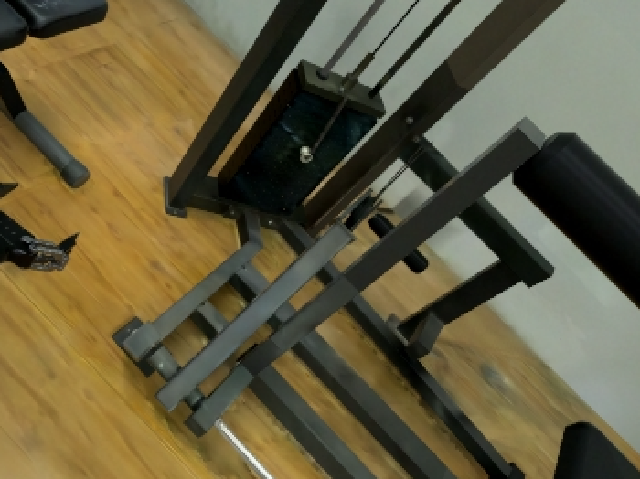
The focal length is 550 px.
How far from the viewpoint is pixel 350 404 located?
1.545 m

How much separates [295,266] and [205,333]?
13.51 inches

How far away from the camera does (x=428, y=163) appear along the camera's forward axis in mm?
1614

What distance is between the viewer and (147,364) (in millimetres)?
1277

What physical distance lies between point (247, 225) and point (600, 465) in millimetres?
1022

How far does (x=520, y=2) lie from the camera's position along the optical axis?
1.379m

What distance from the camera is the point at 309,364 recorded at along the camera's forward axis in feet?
5.078

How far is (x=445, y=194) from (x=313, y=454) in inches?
29.87

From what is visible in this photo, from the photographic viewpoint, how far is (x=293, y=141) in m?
1.501

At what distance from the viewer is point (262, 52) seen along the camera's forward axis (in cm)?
128.2

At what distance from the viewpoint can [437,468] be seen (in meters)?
1.567

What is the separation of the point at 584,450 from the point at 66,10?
1.372 metres

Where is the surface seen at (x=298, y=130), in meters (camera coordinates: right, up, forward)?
(-0.065, 0.280, 1.473)

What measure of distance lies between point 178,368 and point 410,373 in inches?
32.60

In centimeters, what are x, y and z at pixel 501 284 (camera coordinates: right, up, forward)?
(49.8, -13.4, 168.2)

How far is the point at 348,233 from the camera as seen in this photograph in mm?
1258

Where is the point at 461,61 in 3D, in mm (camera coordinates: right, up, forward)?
(332, 433, 1480)

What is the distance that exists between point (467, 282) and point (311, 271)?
2.196 feet
